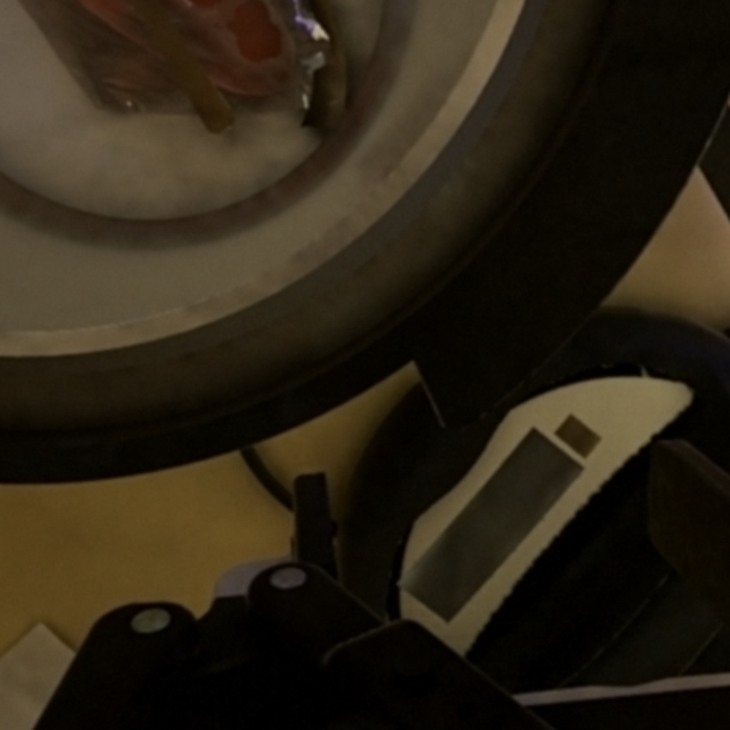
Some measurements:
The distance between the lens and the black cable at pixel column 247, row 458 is 38.9 centimeters.
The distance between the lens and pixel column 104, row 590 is 42.9 centimeters.
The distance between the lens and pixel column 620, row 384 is 38.8 centimeters.
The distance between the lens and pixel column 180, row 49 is 26.6 centimeters.
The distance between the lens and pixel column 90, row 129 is 30.6 centimeters.
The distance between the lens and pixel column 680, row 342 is 39.2 centimeters.
